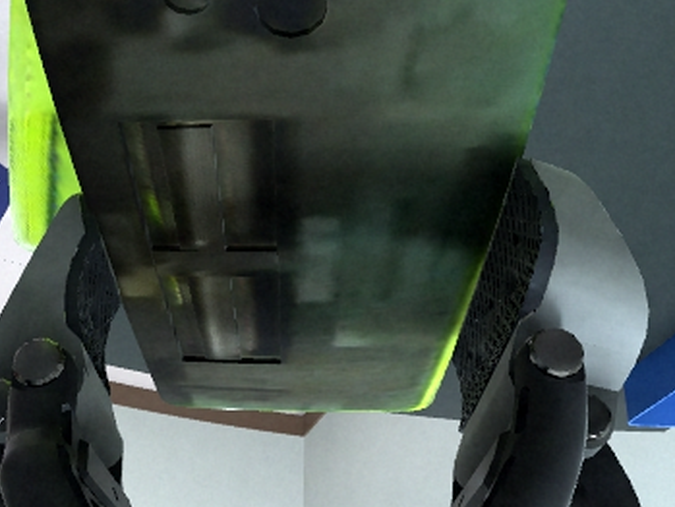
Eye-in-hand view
Question: Which of these two is further from the camera: the point at <347, 227>, the flat rectangular case @ <347, 107>?
Answer: the point at <347, 227>

Question: How far back from the lens is the point at <103, 217>? (in centimetres)
Answer: 11.1 centimeters

Question: Compare the depth of the point at <552, 115> and the point at <517, 376>. Which is farther?
Answer: the point at <552, 115>

Question: The point at <103, 217> and the flat rectangular case @ <347, 107>: distance? (in centimetres)
Answer: 5.2 centimeters

Question: Seen from the camera, which is farther off, the point at <374, 55> or the point at <225, 399>?
Answer: the point at <225, 399>

Question: How far off is the point at <227, 24> from whoever took this picture? (in centimetres)
Answer: 8.1 centimeters

